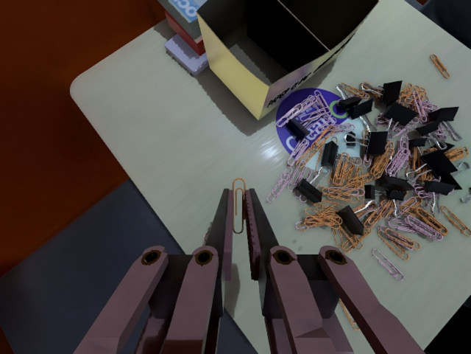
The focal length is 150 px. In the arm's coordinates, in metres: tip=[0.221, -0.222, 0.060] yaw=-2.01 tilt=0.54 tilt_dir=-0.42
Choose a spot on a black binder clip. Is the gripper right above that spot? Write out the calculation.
Black binder clip: pixel (355, 110)
Going straight down, the gripper lands at: (238, 201)
Gap right in the picture ≈ 0.170 m
Gap up in the picture ≈ 0.130 m
Picture right, in the arm's axes = (cos(yaw), sin(yaw)) = (cos(-2.01), sin(-2.01)) = (-0.425, -0.905)
Picture up, in the arm's axes = (-sin(yaw), cos(yaw)) = (0.905, -0.425)
Move = gap right × picture right + gap up × picture up = 0.170 × (-0.425, -0.905) + 0.130 × (0.905, -0.425) = (0.045, -0.209) m
Goal = tip + move = (0.221, -0.222) + (0.045, -0.209) = (0.266, -0.431) m
Distance to move = √(0.045² + (-0.209)²) = 0.214 m
Lined up (within 0.02 m)? 0.214 ≥ 0.02, so no
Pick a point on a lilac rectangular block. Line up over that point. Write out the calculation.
Lilac rectangular block: pixel (194, 67)
Going straight down, the gripper lands at: (238, 201)
Gap right in the picture ≈ -0.067 m
Gap up in the picture ≈ 0.207 m
Picture right, in the arm's axes = (cos(yaw), sin(yaw)) = (cos(-2.01), sin(-2.01)) = (-0.425, -0.905)
Picture up, in the arm's axes = (-sin(yaw), cos(yaw)) = (0.905, -0.425)
Move = gap right × picture right + gap up × picture up = -0.067 × (-0.425, -0.905) + 0.207 × (0.905, -0.425) = (0.216, -0.027) m
Goal = tip + move = (0.221, -0.222) + (0.216, -0.027) = (0.437, -0.249) m
Distance to move = √(0.216² + (-0.027)²) = 0.218 m
Lined up to begin with (within 0.02 m)? 0.218 ≥ 0.02, so no
